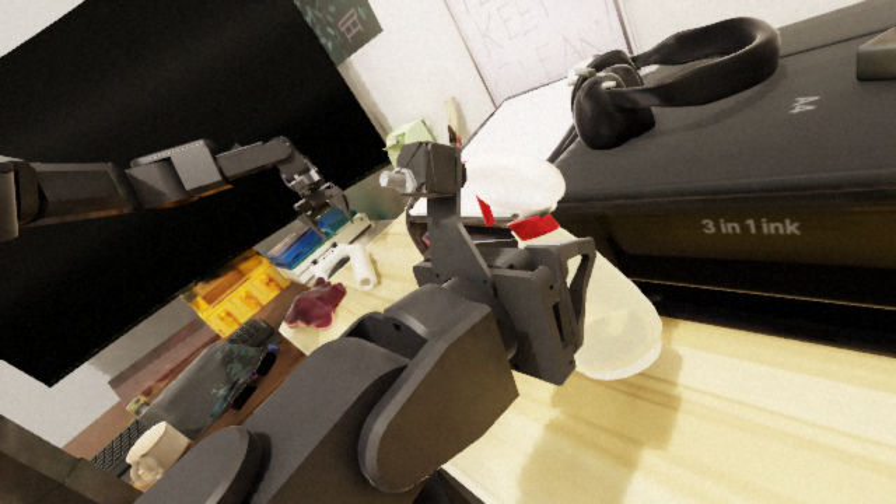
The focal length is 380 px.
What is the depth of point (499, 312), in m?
0.198
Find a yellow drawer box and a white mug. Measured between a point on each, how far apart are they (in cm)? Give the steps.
Yellow drawer box: at (247, 287), depth ≈ 118.0 cm
White mug: at (164, 452), depth ≈ 69.4 cm
Offset in the image plane ≈ 27.8 cm
Depth offset = 118.0 - 69.4 = 48.6 cm
Total distance = √(offset in the image plane² + depth offset²) = √(27.8² + 48.6²) = 56.0 cm
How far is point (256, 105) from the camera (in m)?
0.968
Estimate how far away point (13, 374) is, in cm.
127.7
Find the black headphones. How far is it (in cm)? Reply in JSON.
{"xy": [602, 118], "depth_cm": 38.1}
